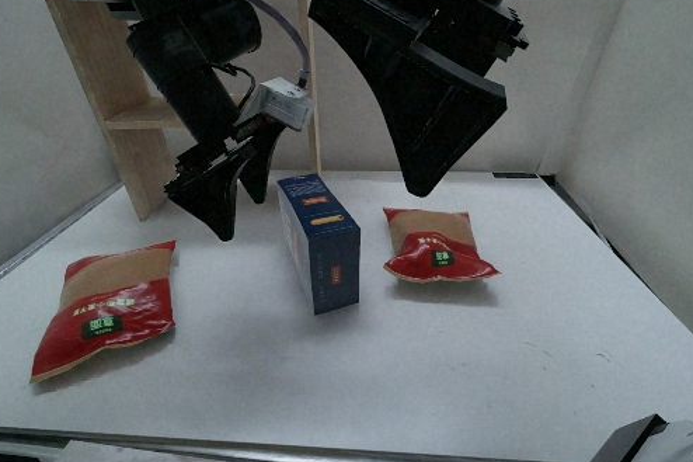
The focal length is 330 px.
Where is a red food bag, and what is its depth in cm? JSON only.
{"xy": [451, 235], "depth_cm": 57.0}
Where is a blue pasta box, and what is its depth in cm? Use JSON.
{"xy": [323, 238], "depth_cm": 42.8}
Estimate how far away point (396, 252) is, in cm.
58.6
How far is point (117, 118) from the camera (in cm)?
62.7
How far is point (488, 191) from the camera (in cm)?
81.1
